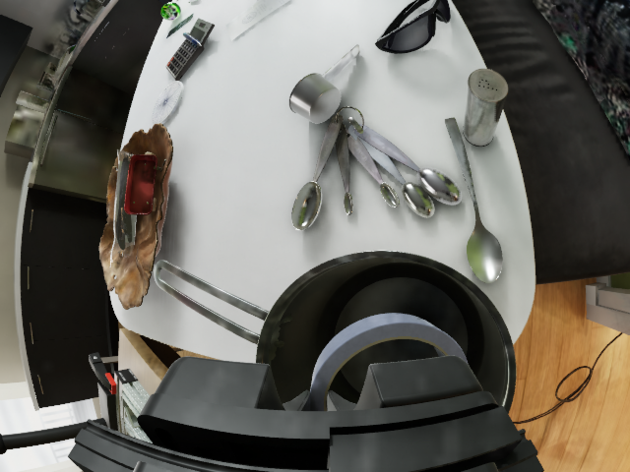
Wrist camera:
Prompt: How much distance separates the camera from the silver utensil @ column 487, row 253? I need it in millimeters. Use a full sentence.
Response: Looking through the camera, the silver utensil @ column 487, row 253 is about 206 millimetres away.

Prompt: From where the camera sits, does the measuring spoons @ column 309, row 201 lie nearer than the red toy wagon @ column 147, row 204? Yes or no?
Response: Yes.

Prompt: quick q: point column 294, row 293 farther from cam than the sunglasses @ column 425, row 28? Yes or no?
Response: No.

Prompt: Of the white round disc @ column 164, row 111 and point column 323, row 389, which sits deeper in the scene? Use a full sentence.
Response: Between the white round disc @ column 164, row 111 and point column 323, row 389, the object deeper in the scene is the white round disc @ column 164, row 111.

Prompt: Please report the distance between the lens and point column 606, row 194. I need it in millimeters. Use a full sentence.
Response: From the lens, point column 606, row 194 is about 280 millimetres away.

